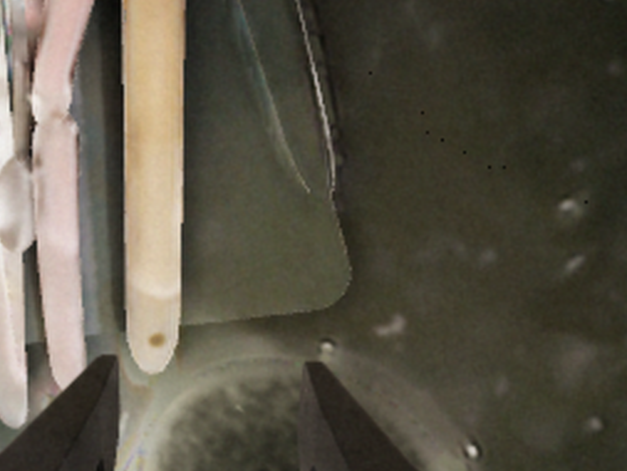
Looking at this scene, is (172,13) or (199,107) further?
(199,107)

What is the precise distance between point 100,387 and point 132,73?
0.413ft

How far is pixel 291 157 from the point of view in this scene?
0.696 ft

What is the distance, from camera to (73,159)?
0.220 metres

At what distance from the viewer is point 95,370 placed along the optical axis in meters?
0.100

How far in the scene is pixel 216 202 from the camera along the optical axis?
0.228 m

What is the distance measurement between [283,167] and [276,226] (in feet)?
0.067

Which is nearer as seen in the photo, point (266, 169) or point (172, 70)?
point (172, 70)

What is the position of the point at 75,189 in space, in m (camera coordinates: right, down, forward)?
(-0.079, -0.015, 0.225)

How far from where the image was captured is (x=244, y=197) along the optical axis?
0.743 feet

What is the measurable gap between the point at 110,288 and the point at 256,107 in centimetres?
8.6

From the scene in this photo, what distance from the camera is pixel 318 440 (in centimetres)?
9.7

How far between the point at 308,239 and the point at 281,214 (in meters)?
0.012

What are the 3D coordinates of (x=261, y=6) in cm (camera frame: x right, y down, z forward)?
(-1.5, -6.5, 19.4)

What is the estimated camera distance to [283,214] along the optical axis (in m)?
0.227

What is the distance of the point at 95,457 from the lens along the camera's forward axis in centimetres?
9.2
